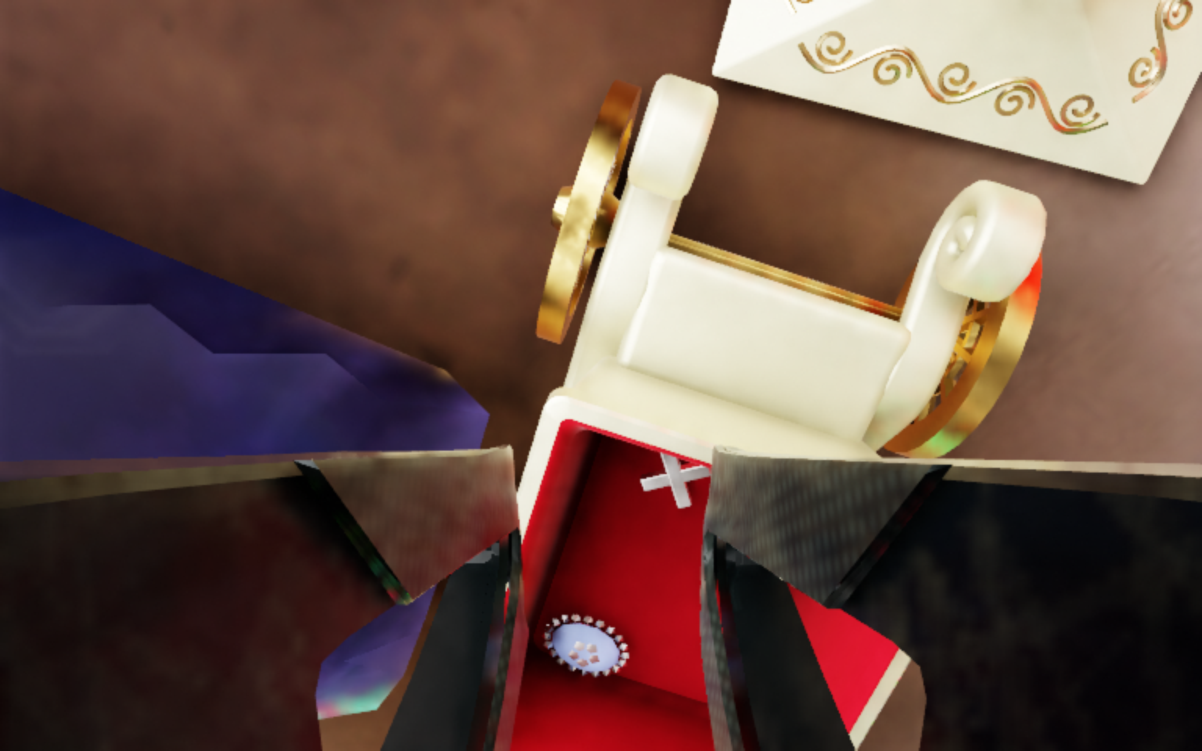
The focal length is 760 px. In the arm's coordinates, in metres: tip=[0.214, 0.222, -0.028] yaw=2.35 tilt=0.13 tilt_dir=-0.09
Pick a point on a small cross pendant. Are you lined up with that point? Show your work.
Small cross pendant: pixel (670, 474)
Spot straight below the gripper: (619, 428)
Gap right in the image ≈ 0.008 m
Gap up in the image ≈ -0.026 m
Image right, in the arm's axes = (cos(yaw), sin(yaw)) = (cos(2.35), sin(2.35)) = (-0.703, 0.711)
Image up, in the arm's axes = (-sin(yaw), cos(yaw)) = (-0.711, -0.703)
Move = gap right * image right + gap up * image up = 0.008 * (-0.703, 0.711) + (-0.026) * (-0.711, -0.703) = (0.013, 0.024) m
Target = tip + move = (0.214, 0.222) + (0.013, 0.024) = (0.227, 0.246) m
Distance to move = sqrt(0.013^2 + 0.024^2) = 0.027 m
Lined up (within 0.02 m)? 0.027 >= 0.02, so no
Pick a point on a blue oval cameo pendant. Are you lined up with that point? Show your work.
Blue oval cameo pendant: pixel (575, 646)
Spot straight below the gripper: (619, 428)
Gap right in the image ≈ -0.012 m
Gap up in the image ≈ -0.067 m
Image right, in the arm's axes = (cos(yaw), sin(yaw)) = (cos(2.35), sin(2.35)) = (-0.703, 0.711)
Image up, in the arm's axes = (-sin(yaw), cos(yaw)) = (-0.711, -0.703)
Move = gap right * image right + gap up * image up = -0.012 * (-0.703, 0.711) + (-0.067) * (-0.711, -0.703) = (0.056, 0.039) m
Target = tip + move = (0.214, 0.222) + (0.056, 0.039) = (0.270, 0.261) m
Distance to move = sqrt(0.056^2 + 0.039^2) = 0.068 m
Lined up (within 0.02 m)? 0.068 >= 0.02, so no
